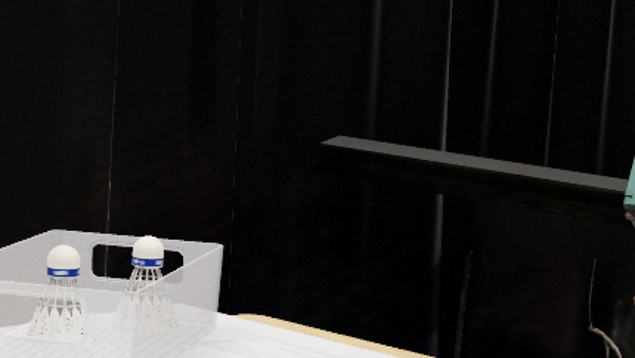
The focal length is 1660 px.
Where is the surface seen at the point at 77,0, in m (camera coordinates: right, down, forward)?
(-0.352, -0.261, 2.434)

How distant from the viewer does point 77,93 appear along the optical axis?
2.45 meters

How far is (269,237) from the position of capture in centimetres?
272.2

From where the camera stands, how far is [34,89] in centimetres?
240.3

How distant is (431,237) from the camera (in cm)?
262.3

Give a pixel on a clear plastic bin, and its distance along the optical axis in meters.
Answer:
(139, 326), 1.208 meters

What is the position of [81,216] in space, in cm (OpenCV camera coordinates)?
(-35.0, 5.6, 246.6)

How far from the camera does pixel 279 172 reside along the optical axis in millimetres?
2706

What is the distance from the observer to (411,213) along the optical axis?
8.677 ft

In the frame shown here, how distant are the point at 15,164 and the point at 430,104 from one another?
2.166 ft

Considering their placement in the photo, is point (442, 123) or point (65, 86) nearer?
point (65, 86)

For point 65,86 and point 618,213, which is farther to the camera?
point 65,86

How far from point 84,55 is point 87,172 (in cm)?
17.3

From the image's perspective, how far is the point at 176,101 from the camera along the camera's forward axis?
2.63 metres

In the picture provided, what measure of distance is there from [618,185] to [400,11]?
61.9cm

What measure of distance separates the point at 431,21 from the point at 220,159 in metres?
0.41

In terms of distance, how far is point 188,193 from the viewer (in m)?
2.67
